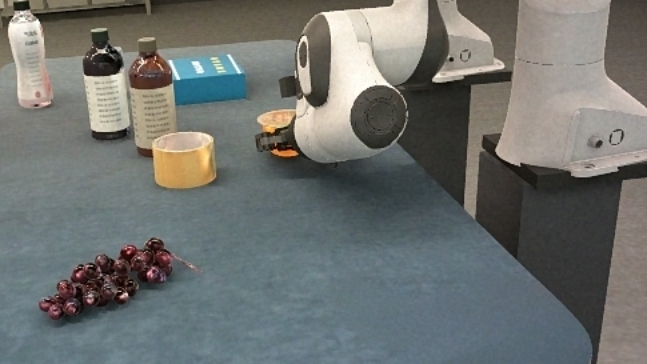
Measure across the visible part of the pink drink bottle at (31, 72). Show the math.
Real size ≈ 18.3 cm
Edge pixels: (22, 10), (37, 107)
Size in the image = √((37 − 22)² + (107 − 10)²) = 98 px
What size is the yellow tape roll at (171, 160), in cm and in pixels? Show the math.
Real size ≈ 8.7 cm
Edge pixels: (153, 162), (214, 157)
Size in the image = √((214 − 153)² + (162 − 157)²) = 61 px
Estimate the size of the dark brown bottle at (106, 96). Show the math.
Real size ≈ 15.9 cm
Edge pixels: (101, 42), (111, 139)
Size in the image = √((111 − 101)² + (139 − 42)²) = 98 px
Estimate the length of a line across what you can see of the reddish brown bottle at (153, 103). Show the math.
Real size ≈ 6.5 cm
Edge pixels: (132, 106), (174, 101)
Size in the image = √((174 − 132)² + (106 − 101)²) = 42 px
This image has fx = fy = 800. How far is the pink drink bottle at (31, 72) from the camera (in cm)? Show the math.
Distance = focal length × real size / size in the image = 800 × 18.3 / 98 = 149.4 cm
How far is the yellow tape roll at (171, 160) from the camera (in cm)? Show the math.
Distance = focal length × real size / size in the image = 800 × 8.7 / 61 = 114.1 cm
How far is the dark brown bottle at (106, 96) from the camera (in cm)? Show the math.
Distance = focal length × real size / size in the image = 800 × 15.9 / 98 = 129.8 cm
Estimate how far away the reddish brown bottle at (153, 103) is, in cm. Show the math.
Distance = focal length × real size / size in the image = 800 × 6.5 / 42 = 123.8 cm
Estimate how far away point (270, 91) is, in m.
1.560
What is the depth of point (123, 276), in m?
0.862
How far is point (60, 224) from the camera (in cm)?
103.5
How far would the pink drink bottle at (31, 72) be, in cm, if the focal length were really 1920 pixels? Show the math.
Distance = focal length × real size / size in the image = 1920 × 18.3 / 98 = 358.5 cm
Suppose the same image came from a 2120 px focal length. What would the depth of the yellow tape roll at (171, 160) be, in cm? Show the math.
Distance = focal length × real size / size in the image = 2120 × 8.7 / 61 = 302.4 cm
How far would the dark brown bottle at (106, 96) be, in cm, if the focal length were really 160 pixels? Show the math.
Distance = focal length × real size / size in the image = 160 × 15.9 / 98 = 26.0 cm
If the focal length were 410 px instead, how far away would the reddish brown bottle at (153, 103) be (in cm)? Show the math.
Distance = focal length × real size / size in the image = 410 × 6.5 / 42 = 63.5 cm
